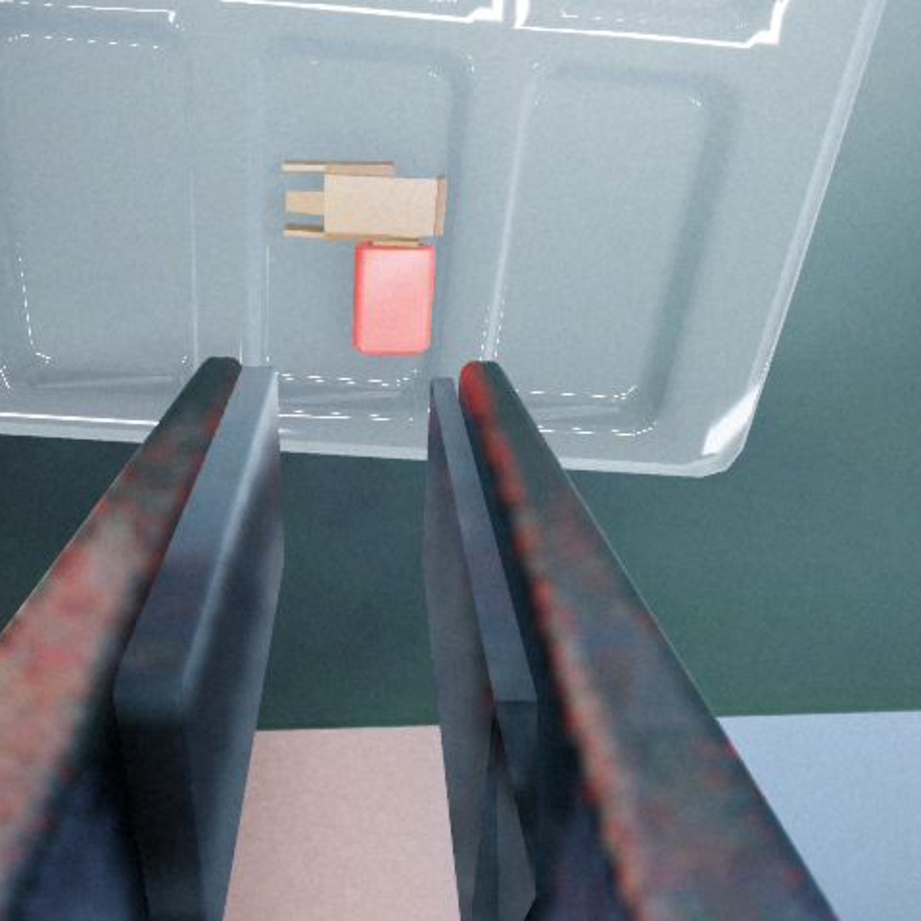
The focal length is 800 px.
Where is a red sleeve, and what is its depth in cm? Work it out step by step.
Pixel: (384, 309)
Endpoints: (391, 354), (394, 245)
Size in the image = √((394 − 391)² + (354 − 245)²) = 109 px
Physical size ≈ 1.1 cm
Depth = focal length × physical size / size in the image = 800 × 1.1 / 109 = 8.1 cm
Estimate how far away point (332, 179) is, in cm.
7.5
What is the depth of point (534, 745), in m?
0.037
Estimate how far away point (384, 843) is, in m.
0.403
